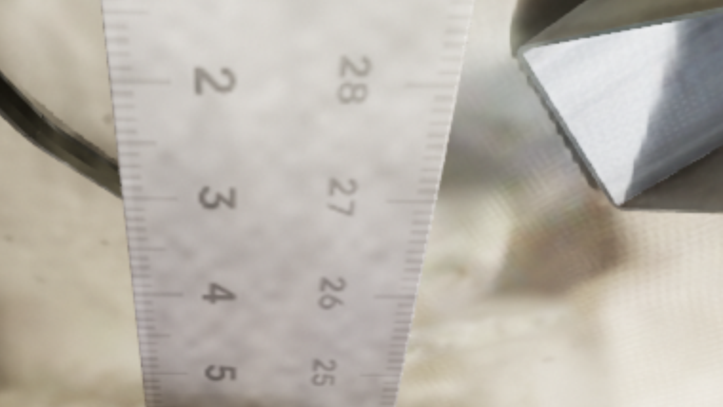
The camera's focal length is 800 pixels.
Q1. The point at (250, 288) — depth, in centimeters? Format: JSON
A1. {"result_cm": 6.7}

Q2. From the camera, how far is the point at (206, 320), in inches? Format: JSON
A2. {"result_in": 2.7}

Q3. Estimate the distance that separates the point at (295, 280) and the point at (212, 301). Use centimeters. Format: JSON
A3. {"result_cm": 0.8}

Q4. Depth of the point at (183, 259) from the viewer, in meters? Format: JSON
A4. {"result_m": 0.065}

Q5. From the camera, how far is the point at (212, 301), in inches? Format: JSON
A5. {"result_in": 2.7}

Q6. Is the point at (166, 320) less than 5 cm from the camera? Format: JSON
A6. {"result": false}

